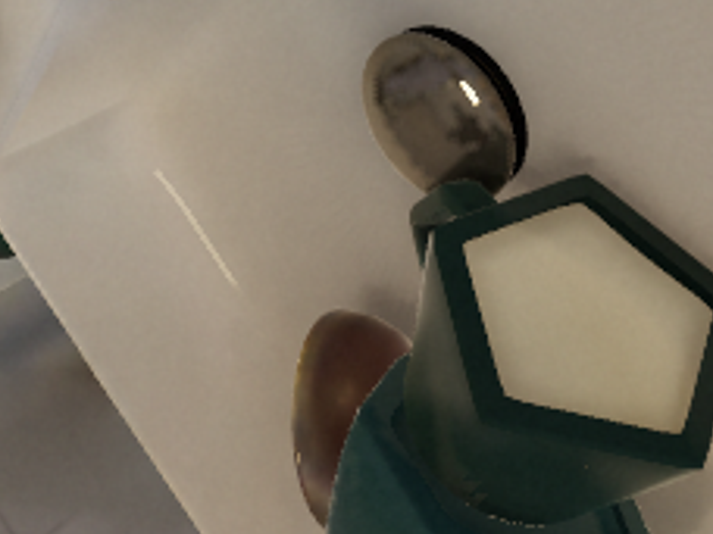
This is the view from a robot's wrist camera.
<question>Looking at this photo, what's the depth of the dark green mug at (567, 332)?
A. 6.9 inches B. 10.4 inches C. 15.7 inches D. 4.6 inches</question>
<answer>B.</answer>
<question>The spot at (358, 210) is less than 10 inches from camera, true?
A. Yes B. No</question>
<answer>B.</answer>
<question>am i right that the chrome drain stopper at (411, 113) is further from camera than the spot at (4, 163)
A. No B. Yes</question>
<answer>A.</answer>
